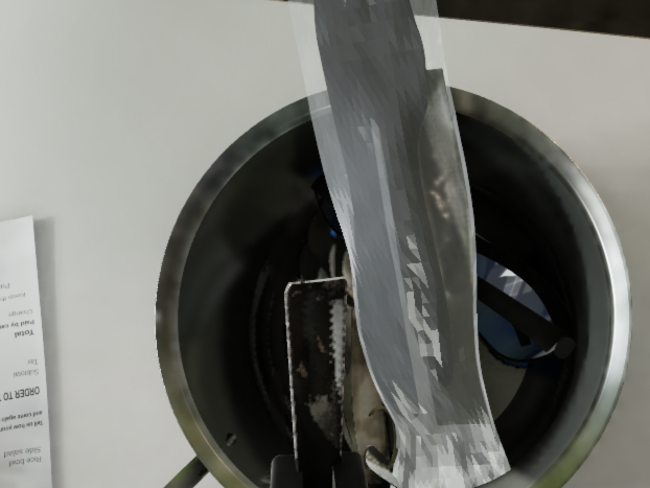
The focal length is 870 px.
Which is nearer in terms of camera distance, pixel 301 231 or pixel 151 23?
pixel 301 231

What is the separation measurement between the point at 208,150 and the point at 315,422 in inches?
11.70

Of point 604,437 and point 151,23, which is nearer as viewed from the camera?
point 604,437

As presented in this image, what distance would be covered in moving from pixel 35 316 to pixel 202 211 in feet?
0.533

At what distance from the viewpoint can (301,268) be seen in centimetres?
42.4

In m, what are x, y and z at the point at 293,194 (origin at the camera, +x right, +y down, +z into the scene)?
(-0.015, -0.023, 0.401)

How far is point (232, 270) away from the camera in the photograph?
0.390 meters

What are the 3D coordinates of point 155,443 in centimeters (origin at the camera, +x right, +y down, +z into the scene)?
(-8.5, 9.9, 43.2)

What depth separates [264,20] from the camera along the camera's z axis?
462mm

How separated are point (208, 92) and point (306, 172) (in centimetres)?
10.2

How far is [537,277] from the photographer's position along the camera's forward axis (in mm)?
388

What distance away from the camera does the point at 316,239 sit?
16.62 inches

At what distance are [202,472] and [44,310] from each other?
6.84 inches

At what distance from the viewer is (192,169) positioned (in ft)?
1.491

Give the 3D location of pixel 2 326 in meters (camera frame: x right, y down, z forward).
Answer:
(-0.171, 0.044, 0.457)

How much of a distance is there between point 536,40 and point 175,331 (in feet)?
0.762

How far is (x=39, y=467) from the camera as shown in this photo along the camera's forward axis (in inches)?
17.26

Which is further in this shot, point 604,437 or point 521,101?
point 521,101

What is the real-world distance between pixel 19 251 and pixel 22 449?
0.104m

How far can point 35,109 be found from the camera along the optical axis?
479mm

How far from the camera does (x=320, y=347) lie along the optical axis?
172 mm

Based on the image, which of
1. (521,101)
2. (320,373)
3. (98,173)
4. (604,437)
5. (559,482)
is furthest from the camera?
(98,173)

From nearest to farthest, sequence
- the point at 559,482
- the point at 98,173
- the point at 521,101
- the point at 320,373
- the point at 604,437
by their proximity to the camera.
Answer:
the point at 320,373 → the point at 559,482 → the point at 604,437 → the point at 521,101 → the point at 98,173
